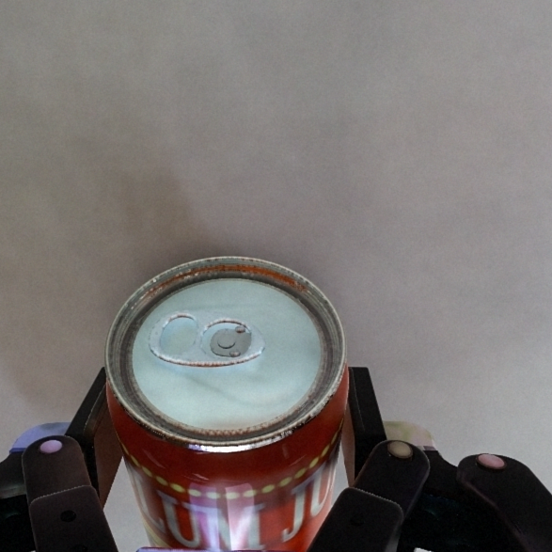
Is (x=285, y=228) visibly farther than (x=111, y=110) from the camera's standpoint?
Yes

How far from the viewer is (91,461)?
149 mm

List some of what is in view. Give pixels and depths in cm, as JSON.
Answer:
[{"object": "red can", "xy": [260, 466], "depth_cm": 13.6}]

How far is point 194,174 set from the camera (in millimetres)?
188

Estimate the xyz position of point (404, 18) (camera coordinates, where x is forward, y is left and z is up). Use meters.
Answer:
(0.164, -0.032, 0.063)

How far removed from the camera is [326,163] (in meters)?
0.187

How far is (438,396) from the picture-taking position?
244 mm

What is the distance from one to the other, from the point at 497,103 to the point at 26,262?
0.474ft

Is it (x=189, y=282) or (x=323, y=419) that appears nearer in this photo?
(x=323, y=419)

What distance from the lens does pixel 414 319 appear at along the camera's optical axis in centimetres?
22.2

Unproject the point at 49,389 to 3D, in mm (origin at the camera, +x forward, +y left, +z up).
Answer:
(238, 81, -41)

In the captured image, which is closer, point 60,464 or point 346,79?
point 60,464

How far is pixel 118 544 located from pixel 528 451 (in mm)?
181

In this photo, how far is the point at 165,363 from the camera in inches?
5.74

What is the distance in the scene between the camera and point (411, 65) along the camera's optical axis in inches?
6.73

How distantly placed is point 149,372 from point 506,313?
5.09 inches

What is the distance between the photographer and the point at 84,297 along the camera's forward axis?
0.701 ft
